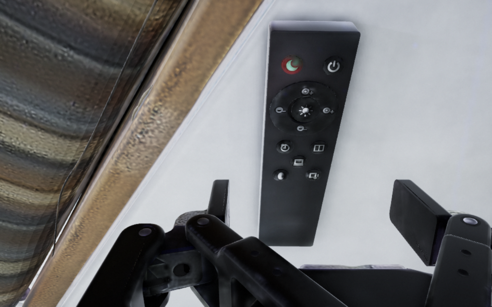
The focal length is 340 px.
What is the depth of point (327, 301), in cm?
7.4
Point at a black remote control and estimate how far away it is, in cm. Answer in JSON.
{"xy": [297, 125], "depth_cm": 17.1}
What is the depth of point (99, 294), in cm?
8.2
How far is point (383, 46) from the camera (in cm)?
16.3
